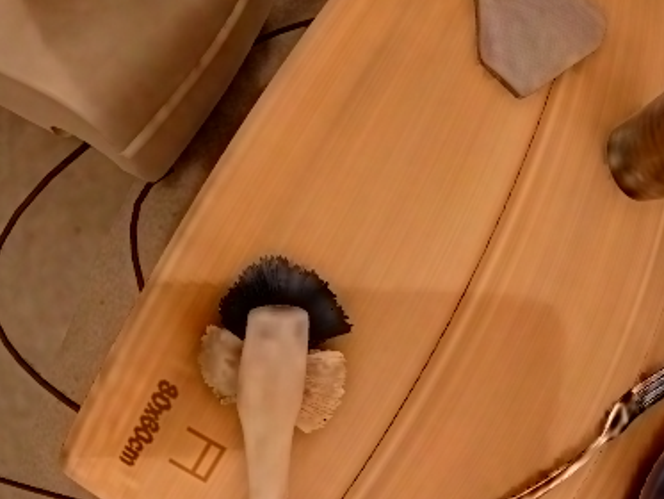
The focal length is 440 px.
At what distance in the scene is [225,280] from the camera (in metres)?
0.219

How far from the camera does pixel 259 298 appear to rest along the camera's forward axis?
0.198 meters

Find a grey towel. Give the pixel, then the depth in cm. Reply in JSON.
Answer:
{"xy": [540, 24], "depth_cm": 24.6}

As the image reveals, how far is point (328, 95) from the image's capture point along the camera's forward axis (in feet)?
0.767

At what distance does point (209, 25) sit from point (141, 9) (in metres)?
0.110

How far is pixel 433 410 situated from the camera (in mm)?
224

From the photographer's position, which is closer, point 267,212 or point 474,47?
point 267,212

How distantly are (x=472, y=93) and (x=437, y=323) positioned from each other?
0.134m

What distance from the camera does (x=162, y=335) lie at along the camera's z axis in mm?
212

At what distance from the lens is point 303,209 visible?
226mm

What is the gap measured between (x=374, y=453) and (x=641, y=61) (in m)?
0.338

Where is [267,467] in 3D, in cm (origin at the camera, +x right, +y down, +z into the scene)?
(-2.7, 9.8, 18.2)

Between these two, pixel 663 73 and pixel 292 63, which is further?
pixel 663 73

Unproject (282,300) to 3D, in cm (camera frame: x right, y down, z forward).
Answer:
(-2.2, 2.3, 19.5)

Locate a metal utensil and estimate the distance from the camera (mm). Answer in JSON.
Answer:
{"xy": [618, 416], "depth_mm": 233}

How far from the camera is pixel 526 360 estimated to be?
0.232m

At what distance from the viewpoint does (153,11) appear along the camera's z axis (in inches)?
15.57

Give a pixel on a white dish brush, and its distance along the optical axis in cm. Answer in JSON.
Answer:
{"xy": [253, 328], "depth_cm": 18.1}

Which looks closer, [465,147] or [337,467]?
[337,467]

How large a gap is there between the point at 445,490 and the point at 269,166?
20.5cm
